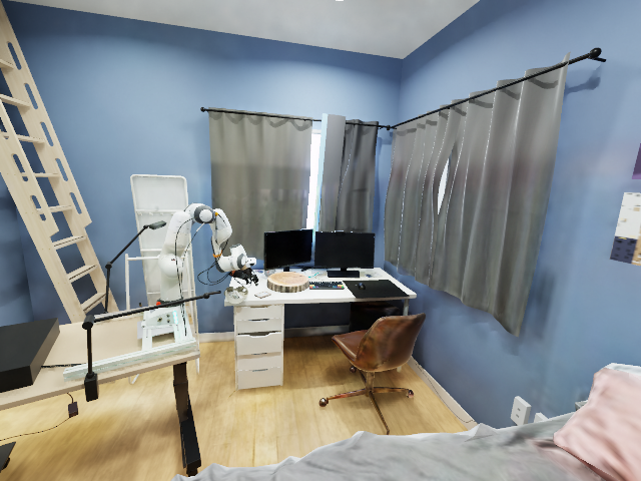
1. Depth check: which is nearer the camera, the black monitor near x=294, y=242 or the brown chair near x=391, y=342?
The brown chair.
2. Give me the depth of the white drawer near x=258, y=311.
6.7 feet.
3. Give the depth of the surface at x=407, y=234 relative to the camera.
7.9 feet.
4. Am I right that the surface at x=267, y=311 is closer to the camera than the surface at x=538, y=192, or not?
No.
5. Depth to the surface at x=135, y=414, please.
6.2 feet.
6. Compare the surface at x=554, y=255 with the surface at x=367, y=297: which one is closer to the camera?
The surface at x=554, y=255.
7. I need to know which is nearer the camera, the lowest drawer near x=269, y=374 or the surface at x=497, y=141.
The surface at x=497, y=141.
